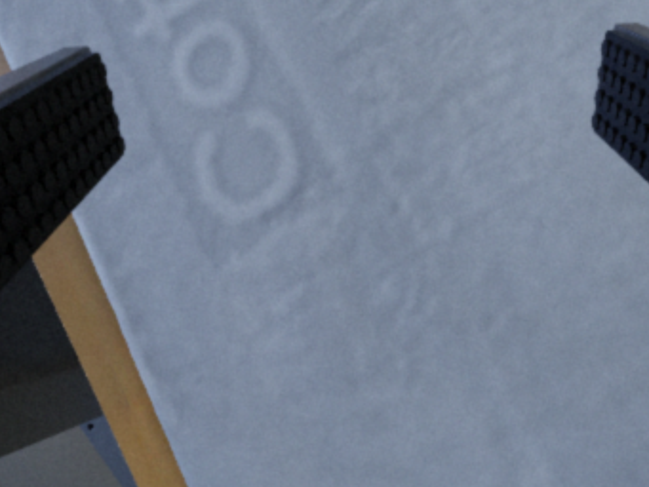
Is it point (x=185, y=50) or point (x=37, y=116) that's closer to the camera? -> point (x=37, y=116)
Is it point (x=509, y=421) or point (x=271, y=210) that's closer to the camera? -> point (x=509, y=421)
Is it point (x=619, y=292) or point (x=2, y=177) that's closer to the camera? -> point (x=2, y=177)
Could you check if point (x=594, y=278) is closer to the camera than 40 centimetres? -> yes
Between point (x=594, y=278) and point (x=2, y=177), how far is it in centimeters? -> 22.1
